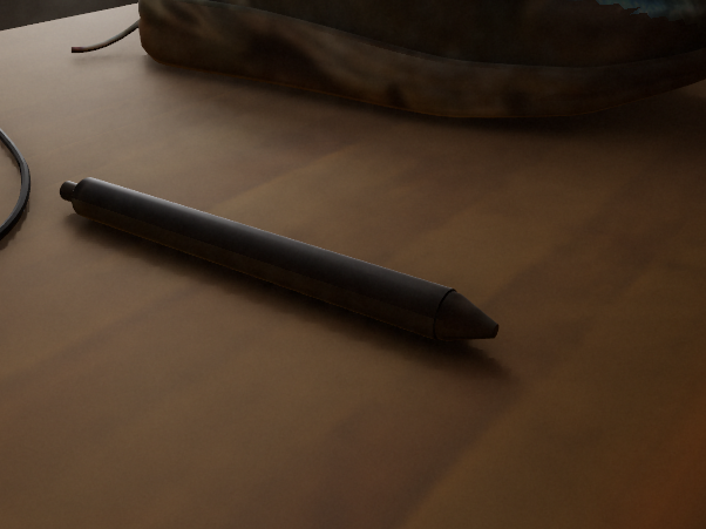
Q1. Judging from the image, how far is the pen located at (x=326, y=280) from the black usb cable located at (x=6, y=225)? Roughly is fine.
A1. 10 centimeters

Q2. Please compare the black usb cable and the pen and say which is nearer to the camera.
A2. the pen

